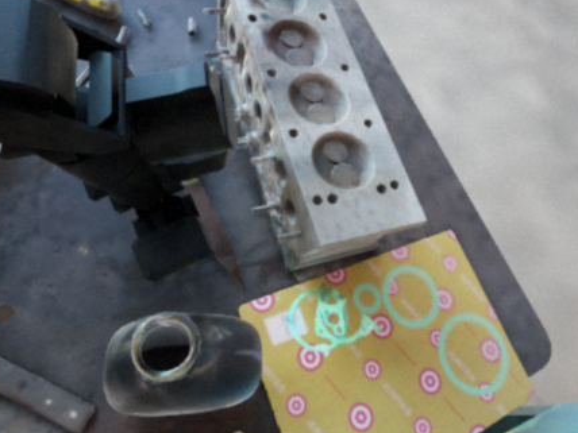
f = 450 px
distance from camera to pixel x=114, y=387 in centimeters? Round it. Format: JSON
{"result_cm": 28}

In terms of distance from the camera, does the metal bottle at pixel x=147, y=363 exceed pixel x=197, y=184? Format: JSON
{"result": false}

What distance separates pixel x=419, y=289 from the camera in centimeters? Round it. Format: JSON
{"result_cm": 54}

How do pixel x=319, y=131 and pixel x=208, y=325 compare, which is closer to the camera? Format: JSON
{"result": "pixel x=208, y=325"}

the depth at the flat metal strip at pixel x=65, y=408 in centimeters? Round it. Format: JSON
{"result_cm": 41}

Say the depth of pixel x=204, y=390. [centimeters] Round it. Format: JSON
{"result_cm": 28}

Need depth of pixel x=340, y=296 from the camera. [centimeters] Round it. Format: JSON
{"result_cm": 51}

